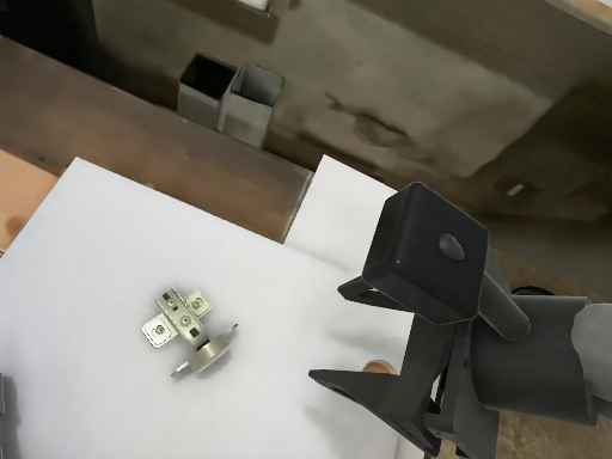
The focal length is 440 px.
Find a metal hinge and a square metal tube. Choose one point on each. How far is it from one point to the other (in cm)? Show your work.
Metal hinge: at (179, 323), depth ≈ 32.7 cm
Square metal tube: at (264, 91), depth ≈ 105.8 cm
Offset in the image plane ≈ 40.2 cm
Depth offset = 105.8 - 32.7 = 73.1 cm
Distance = √(offset in the image plane² + depth offset²) = √(40.2² + 73.1²) = 83.4 cm
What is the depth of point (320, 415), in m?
0.344
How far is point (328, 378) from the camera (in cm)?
25.0
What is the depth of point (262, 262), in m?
0.386
